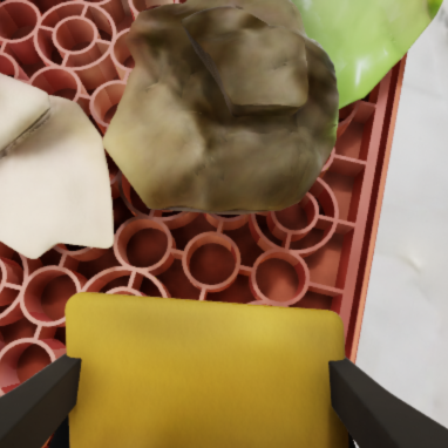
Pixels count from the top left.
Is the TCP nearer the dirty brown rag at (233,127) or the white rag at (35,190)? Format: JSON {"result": "dirty brown rag"}
